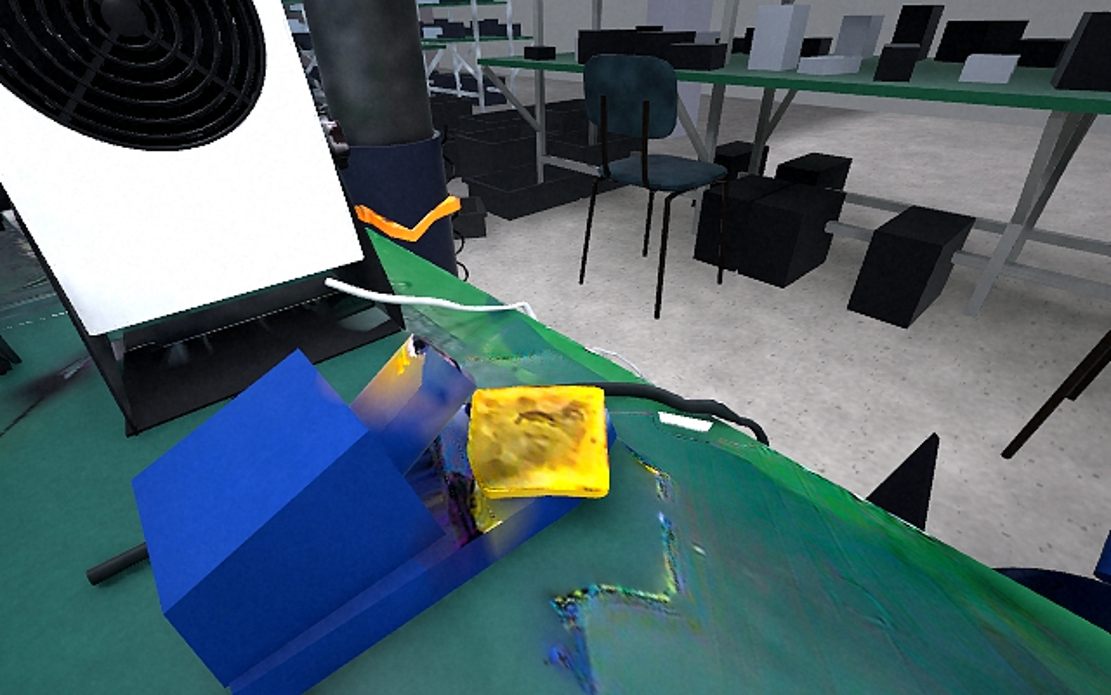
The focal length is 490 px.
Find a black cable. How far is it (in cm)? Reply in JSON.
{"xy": [705, 407], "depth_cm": 24.7}
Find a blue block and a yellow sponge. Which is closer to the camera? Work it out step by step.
Blue block: pixel (259, 511), depth ≈ 12.9 cm
Yellow sponge: pixel (563, 426), depth ≈ 22.0 cm
Depths: 12.9 < 22.0
Closer: blue block
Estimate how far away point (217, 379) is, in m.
0.284
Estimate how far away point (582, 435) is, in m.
0.214
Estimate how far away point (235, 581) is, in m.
0.127
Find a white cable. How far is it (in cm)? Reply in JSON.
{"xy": [351, 289], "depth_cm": 28.8}
